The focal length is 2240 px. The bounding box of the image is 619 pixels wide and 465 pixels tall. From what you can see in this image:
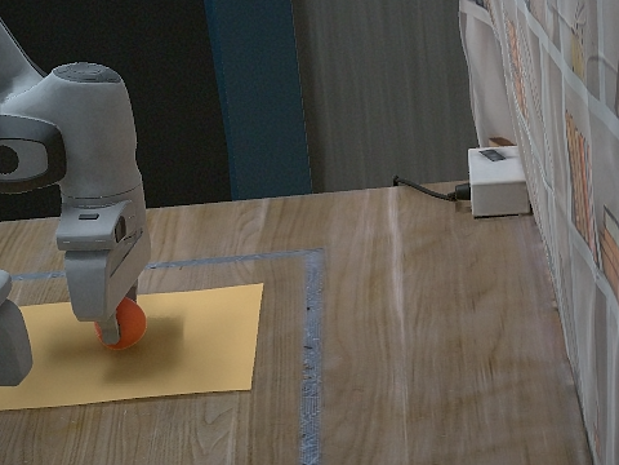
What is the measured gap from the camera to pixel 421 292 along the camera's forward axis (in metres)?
2.541

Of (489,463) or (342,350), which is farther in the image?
(342,350)

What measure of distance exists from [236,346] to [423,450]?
1.166 feet

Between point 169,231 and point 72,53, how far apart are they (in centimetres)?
128.0

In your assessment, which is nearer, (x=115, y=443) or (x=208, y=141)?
(x=115, y=443)

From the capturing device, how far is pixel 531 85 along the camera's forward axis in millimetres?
2298

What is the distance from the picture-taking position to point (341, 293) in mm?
2564

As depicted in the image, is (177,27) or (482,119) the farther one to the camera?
(177,27)

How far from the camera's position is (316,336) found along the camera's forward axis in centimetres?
245.1

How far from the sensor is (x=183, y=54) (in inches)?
159.24

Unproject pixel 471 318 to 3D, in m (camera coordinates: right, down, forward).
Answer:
(0.177, 0.094, 2.453)

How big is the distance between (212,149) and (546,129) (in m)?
1.934

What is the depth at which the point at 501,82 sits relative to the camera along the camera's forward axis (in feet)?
9.596

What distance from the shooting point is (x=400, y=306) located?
2.507 metres

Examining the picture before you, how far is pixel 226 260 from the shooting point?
270.9cm

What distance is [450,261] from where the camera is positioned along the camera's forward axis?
8.608 feet

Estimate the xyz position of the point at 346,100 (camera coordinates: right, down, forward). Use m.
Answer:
(0.068, -0.243, 4.127)

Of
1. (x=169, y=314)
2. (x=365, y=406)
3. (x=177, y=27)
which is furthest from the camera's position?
(x=177, y=27)

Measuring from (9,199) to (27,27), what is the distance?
322mm

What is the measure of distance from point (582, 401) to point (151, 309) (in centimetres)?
60.1

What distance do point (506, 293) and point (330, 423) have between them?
361 mm

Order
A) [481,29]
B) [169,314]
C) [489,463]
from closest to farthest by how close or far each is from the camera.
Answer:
1. [489,463]
2. [169,314]
3. [481,29]

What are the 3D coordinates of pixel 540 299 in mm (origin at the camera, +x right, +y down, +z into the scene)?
(256, 74, 2484)
